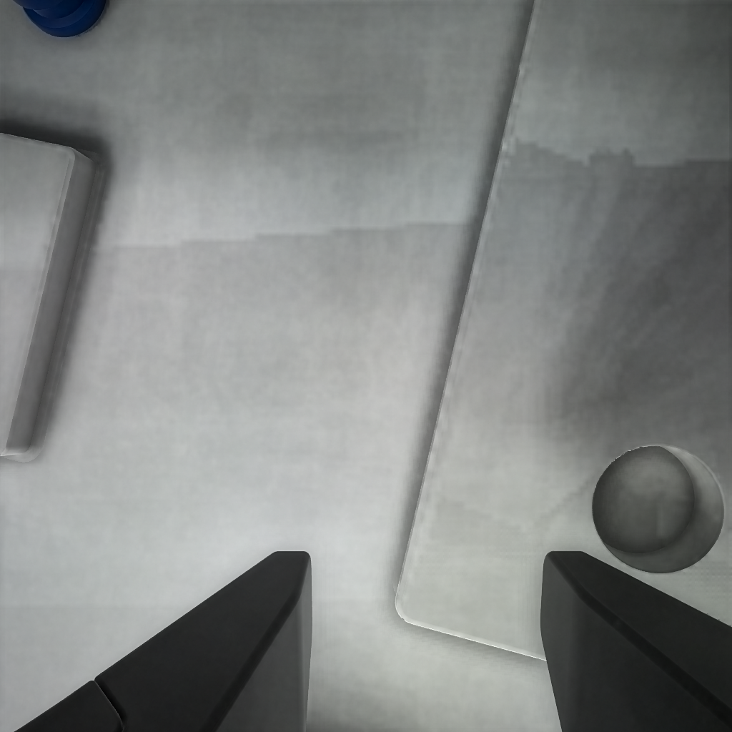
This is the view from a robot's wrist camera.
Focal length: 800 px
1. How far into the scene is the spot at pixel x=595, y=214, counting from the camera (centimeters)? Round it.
around 11 centimeters
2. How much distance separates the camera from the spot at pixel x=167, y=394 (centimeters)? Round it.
around 13 centimeters
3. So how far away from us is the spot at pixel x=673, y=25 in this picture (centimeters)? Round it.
around 11 centimeters
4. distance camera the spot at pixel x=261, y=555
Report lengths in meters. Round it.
around 0.13 meters
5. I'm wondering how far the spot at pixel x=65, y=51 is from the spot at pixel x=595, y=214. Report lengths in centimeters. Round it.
around 9 centimeters
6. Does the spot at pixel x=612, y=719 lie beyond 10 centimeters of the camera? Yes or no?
no
